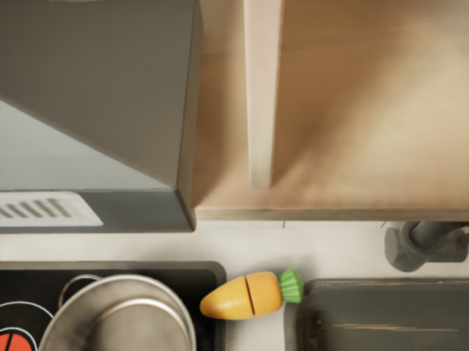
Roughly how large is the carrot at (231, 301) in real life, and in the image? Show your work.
Real size: about 4.7 cm
Edge pixels: (200, 309), (251, 296)
Size in the image = sqrt((251 - 200)^2 + (309 - 296)^2) = 53 px
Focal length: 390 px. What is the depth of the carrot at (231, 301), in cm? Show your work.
Depth = focal length * real size / size in the image = 390 * 4.7 / 53 = 34.6 cm
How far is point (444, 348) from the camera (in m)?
0.386
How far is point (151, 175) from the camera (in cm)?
10.1
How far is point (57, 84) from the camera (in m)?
0.105
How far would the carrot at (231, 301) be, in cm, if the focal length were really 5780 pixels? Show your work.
Depth = focal length * real size / size in the image = 5780 * 4.7 / 53 = 512.6 cm
